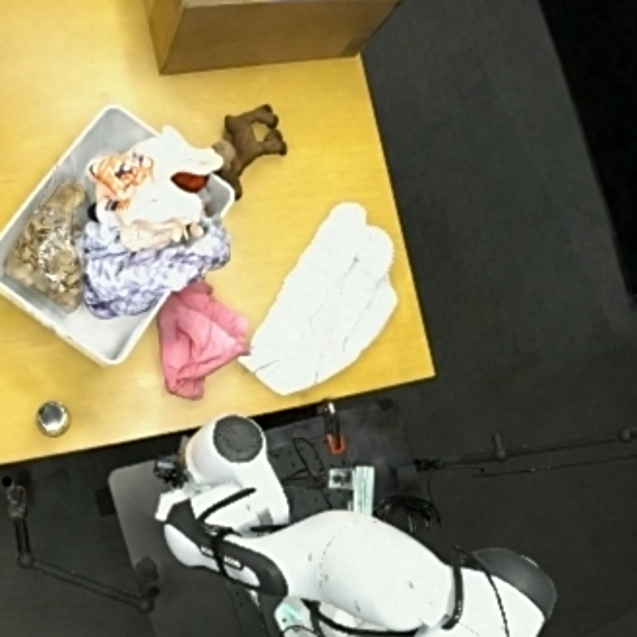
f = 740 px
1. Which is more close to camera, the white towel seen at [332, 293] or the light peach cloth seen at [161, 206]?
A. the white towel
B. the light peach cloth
B
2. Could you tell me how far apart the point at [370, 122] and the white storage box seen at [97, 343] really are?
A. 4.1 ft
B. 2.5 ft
B
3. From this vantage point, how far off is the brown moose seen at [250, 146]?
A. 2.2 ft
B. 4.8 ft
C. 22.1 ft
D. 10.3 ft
B
